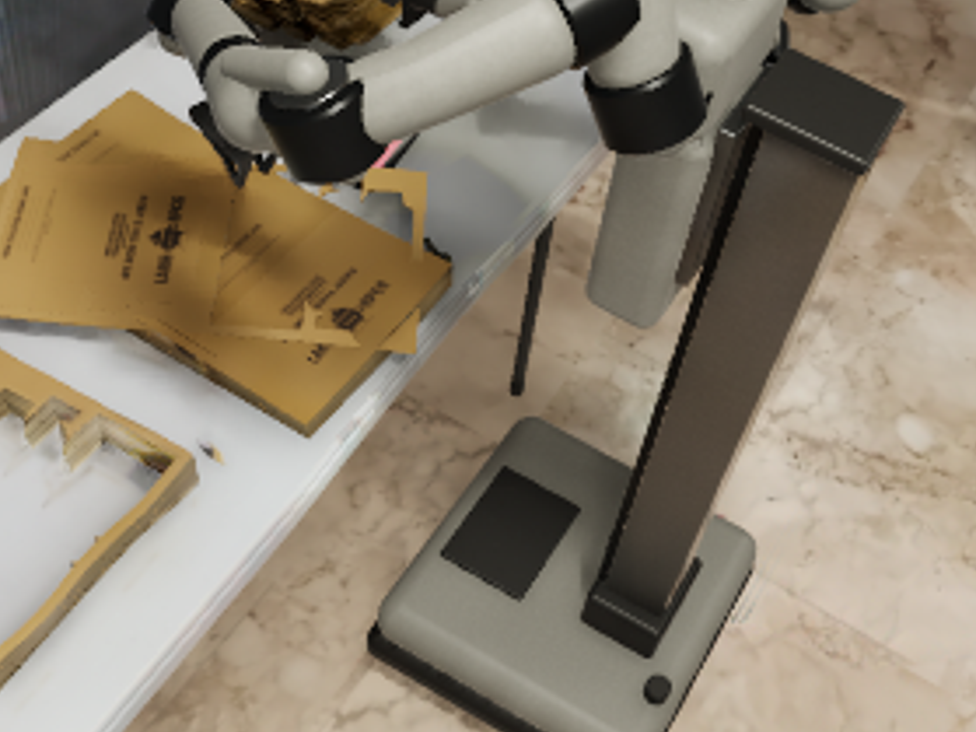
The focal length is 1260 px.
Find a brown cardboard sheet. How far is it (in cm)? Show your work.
Pixel: (96, 236)
Opposite edges: (7, 223), (199, 256)
Size in pixels = sqrt((199 - 7)^2 + (256 - 223)^2) = 195 px
Real size ≈ 22.0 cm
Distance from the camera = focal length * real size / size in pixels = 1260 * 22.0 / 195 = 142.2 cm
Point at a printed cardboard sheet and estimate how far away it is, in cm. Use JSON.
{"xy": [316, 257], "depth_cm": 153.4}
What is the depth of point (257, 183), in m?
1.595
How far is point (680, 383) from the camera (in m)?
1.489
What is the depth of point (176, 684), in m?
1.994
